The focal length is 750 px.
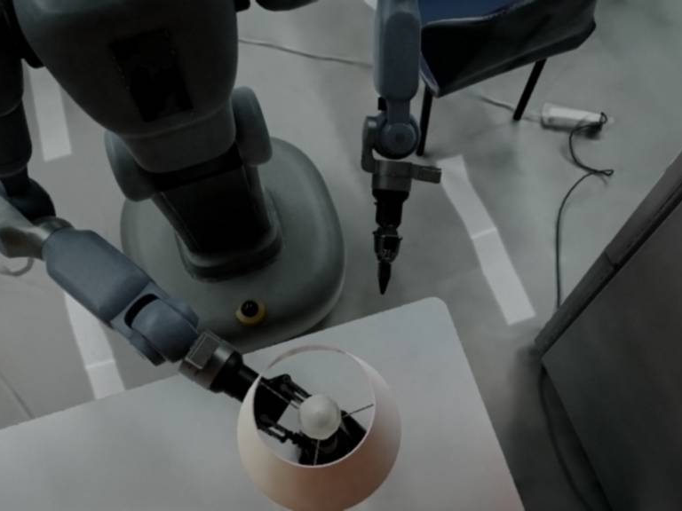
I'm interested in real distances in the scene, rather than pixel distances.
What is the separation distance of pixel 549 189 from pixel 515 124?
0.239 metres

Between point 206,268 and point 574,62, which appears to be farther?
point 574,62

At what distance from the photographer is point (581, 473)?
1.929 m

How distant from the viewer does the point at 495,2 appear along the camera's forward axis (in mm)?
1998

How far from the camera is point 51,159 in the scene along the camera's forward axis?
7.571 feet

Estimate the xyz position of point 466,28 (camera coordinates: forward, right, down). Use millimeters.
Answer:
(1573, 264, -476)

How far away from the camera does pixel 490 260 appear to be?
2.151 m

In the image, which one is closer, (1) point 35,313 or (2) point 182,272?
(2) point 182,272

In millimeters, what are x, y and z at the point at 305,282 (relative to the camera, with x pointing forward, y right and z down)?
(1860, -87, 67)

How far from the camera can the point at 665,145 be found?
2.276 m

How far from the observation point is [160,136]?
111.0cm

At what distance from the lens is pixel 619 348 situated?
4.938 feet

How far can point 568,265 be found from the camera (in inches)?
84.24

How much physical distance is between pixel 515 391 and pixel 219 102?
1.271 meters

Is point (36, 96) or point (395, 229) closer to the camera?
point (395, 229)

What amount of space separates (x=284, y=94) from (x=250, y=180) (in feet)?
3.186

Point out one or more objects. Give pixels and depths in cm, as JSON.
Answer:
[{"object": "white power strip", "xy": [551, 115], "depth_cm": 227.8}]

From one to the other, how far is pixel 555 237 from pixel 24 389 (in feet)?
5.059
